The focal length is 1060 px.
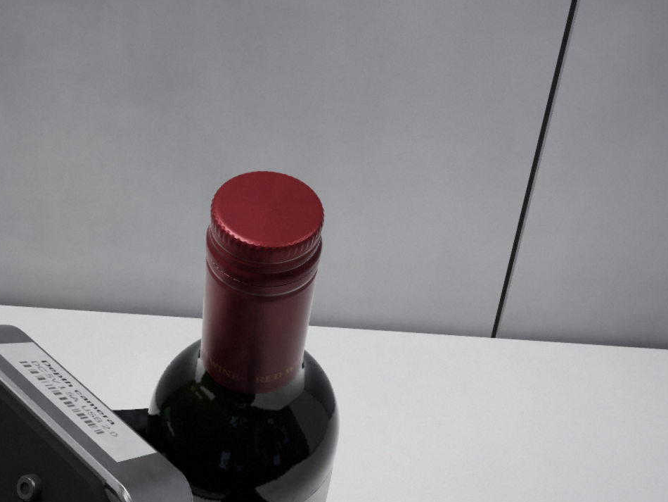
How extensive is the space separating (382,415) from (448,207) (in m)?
0.124

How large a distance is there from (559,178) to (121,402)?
274 millimetres

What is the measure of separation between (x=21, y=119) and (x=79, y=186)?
0.051 metres

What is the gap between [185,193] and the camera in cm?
60.3

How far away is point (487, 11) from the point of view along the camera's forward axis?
528mm

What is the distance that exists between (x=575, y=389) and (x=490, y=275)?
0.083m

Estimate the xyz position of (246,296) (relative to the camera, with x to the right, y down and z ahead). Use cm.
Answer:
(-2.3, 1.2, 27.4)

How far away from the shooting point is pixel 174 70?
1.818 ft

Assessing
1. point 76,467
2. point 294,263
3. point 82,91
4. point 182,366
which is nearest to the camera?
point 76,467

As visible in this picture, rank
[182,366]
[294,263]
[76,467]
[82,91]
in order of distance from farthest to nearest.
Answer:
[82,91] → [182,366] → [294,263] → [76,467]

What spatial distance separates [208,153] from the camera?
0.586m

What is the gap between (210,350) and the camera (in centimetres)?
29.8

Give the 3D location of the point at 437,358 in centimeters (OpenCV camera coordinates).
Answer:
(6.2, 6.5, 64.1)

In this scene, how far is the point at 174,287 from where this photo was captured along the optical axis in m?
0.647

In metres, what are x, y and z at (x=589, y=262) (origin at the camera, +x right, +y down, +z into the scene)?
(0.150, 0.007, 0.627)

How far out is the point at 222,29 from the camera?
53.9 centimetres

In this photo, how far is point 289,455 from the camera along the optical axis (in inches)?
12.32

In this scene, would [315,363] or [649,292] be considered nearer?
[315,363]

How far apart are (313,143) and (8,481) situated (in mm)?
360

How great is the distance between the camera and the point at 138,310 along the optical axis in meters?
0.660

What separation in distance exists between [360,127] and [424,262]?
3.97 inches

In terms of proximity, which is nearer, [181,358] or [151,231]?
[181,358]

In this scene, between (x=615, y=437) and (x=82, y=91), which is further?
(x=615, y=437)
